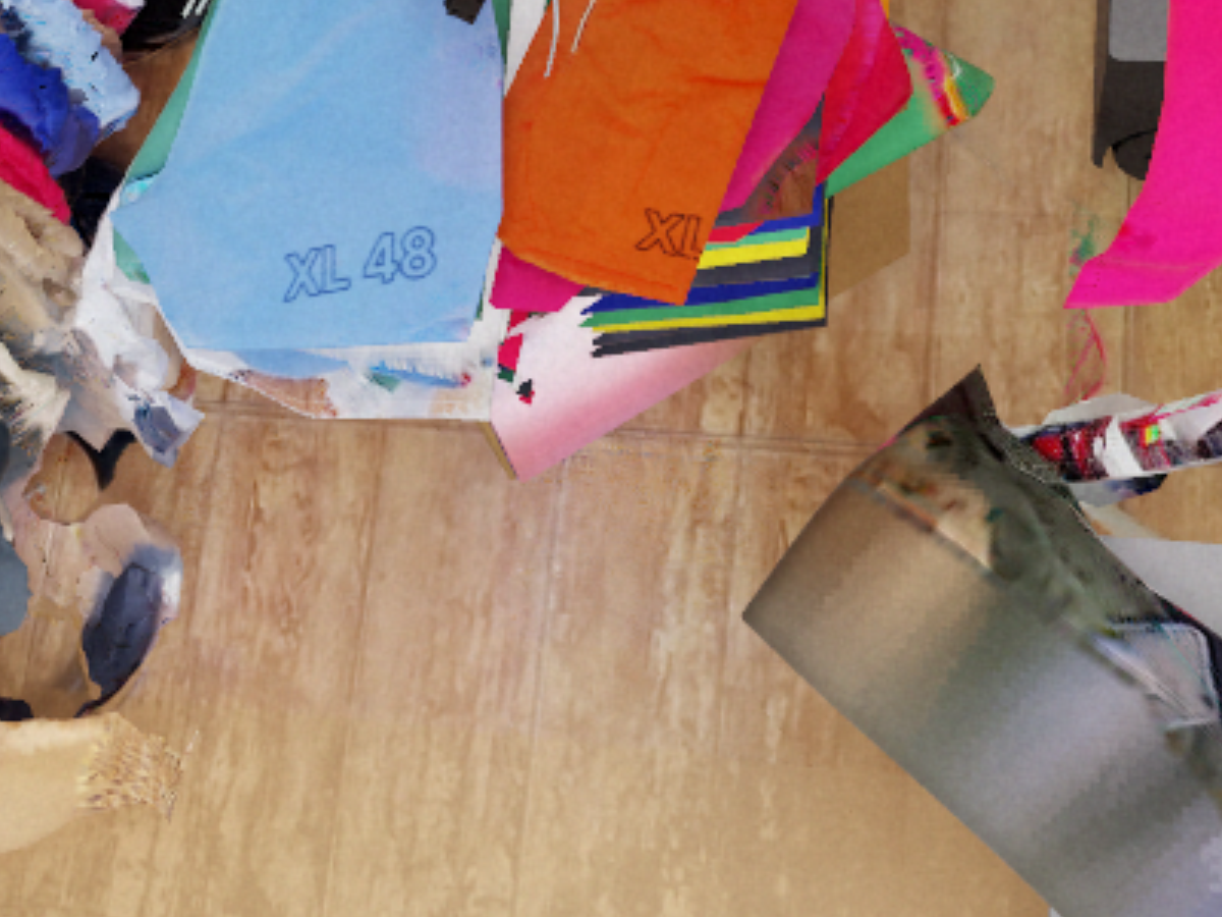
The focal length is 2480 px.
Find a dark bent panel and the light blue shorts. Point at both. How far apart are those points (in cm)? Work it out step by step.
Dark bent panel: at (951, 591), depth ≈ 196.7 cm
Light blue shorts: at (371, 136), depth ≈ 213.9 cm
Offset across the image ≈ 58.8 cm
Depth offset = 213.9 − 196.7 = 17.2 cm
Total distance = √(offset across the image² + depth offset²) = √(58.8² + 17.2²) = 61.3 cm
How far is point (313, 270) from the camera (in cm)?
210.4
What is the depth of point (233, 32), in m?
2.210
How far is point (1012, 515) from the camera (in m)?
1.988
